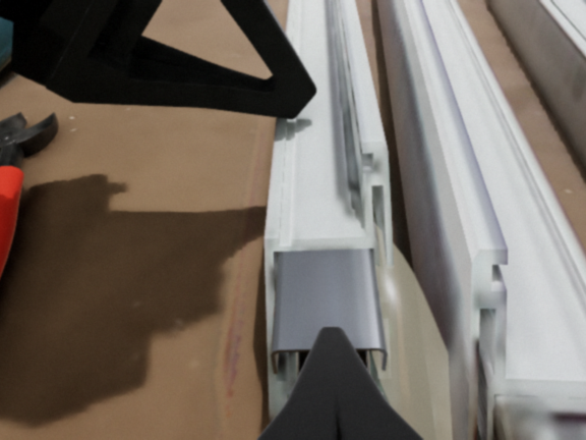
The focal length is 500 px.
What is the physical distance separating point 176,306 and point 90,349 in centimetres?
2.9

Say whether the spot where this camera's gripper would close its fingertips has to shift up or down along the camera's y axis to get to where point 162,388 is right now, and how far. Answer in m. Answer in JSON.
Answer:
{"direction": "down", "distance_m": 0.019}

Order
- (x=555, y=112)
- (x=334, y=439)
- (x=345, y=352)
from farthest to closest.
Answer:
(x=555, y=112)
(x=345, y=352)
(x=334, y=439)

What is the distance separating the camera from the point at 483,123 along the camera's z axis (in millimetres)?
171

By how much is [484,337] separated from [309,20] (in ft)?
0.673

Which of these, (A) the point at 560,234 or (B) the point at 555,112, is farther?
(B) the point at 555,112

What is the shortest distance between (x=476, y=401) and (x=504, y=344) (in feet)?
0.041

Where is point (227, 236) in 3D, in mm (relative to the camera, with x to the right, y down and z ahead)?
(-25, 6, 187)

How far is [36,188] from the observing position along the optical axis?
0.218 meters

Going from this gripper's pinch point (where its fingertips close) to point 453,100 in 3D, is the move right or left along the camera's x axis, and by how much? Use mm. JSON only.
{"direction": "right", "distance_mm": 39}

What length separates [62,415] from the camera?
136mm

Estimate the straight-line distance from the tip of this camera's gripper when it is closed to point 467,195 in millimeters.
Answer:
47

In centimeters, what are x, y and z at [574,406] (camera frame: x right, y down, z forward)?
(5.5, 3.6, 9.5)

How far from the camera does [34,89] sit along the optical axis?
0.970ft

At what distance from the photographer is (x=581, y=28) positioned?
23.4cm

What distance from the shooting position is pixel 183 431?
0.429 ft

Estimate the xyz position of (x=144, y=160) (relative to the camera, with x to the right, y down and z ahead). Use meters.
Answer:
(-0.068, -0.028, 0.231)

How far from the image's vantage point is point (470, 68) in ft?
0.670

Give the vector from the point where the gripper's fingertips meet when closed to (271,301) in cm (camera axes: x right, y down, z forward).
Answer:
(-1.5, -0.7, 2.3)

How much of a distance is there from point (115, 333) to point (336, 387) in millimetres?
101

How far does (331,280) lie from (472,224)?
38mm

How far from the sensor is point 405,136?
201 mm

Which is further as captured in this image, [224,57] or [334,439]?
[224,57]

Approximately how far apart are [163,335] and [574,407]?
112mm

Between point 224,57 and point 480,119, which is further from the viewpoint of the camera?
point 224,57

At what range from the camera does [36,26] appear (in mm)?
129

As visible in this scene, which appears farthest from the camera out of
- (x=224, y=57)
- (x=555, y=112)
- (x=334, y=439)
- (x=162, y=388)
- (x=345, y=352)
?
(x=224, y=57)
